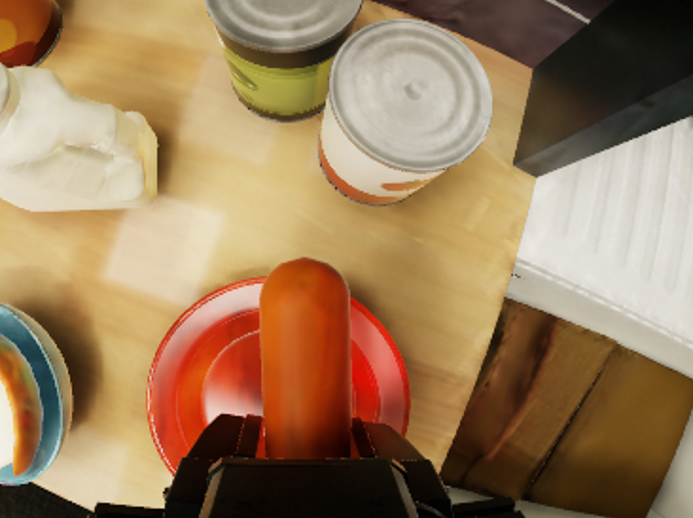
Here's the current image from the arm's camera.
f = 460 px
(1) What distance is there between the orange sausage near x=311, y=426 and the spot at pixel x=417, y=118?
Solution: It comes to 82 mm.
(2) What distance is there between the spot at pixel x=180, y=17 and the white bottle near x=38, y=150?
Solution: It comes to 103 mm.
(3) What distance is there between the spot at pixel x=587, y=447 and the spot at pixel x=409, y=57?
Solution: It comes to 349 mm.
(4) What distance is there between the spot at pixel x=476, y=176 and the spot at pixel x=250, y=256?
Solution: It comes to 93 mm.
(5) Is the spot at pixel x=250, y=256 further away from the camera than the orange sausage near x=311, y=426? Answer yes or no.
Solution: Yes
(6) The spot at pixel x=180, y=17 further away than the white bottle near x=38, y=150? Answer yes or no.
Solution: Yes
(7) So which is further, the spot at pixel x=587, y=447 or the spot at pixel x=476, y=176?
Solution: I think the spot at pixel x=587, y=447.
